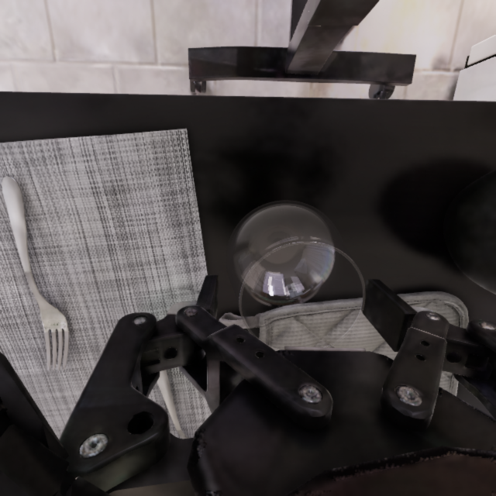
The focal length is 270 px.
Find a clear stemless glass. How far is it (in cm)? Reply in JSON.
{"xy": [298, 304], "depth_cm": 22.6}
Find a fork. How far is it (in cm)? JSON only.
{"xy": [10, 186], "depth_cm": 22.4}
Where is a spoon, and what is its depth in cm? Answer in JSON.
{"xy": [164, 380], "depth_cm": 28.4}
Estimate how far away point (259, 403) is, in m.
0.073
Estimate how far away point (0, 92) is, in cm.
20.9
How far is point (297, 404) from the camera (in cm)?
6.5
